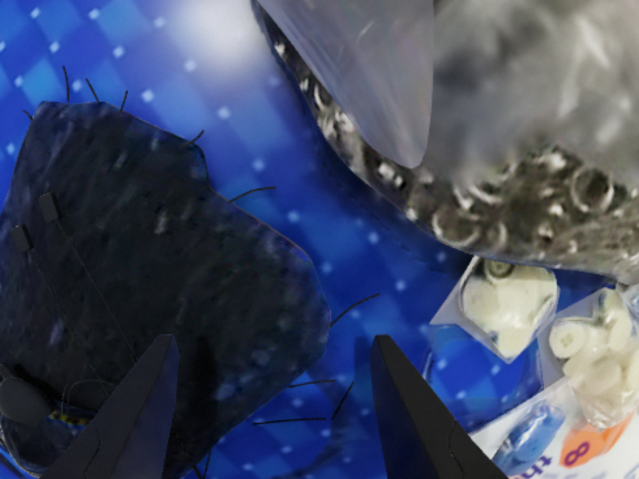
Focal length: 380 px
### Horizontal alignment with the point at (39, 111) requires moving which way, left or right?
left

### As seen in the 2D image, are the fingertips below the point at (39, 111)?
yes

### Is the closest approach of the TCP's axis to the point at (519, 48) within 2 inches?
no

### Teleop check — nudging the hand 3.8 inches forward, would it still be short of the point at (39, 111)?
no

